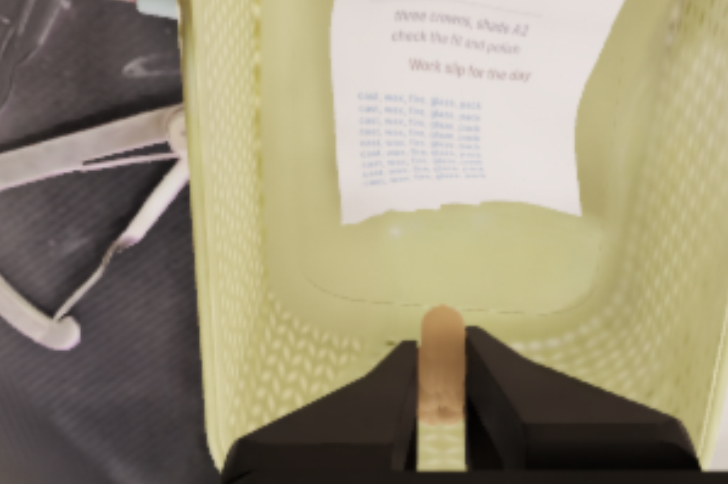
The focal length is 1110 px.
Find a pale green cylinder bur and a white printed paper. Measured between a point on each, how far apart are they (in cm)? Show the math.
Pale green cylinder bur: pixel (161, 6), depth ≈ 28.1 cm
White printed paper: pixel (488, 20), depth ≈ 25.6 cm
Gap across the image ≈ 8.2 cm
Depth gap = 28.1 - 25.6 = 2.5 cm
Total distance = √(gap across the image² + depth gap²) = √(8.2² + 2.5²) = 8.6 cm
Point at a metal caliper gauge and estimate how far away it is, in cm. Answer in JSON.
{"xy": [130, 130], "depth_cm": 29.9}
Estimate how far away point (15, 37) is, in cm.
29.2
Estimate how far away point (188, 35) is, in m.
0.209
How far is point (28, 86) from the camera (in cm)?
29.8
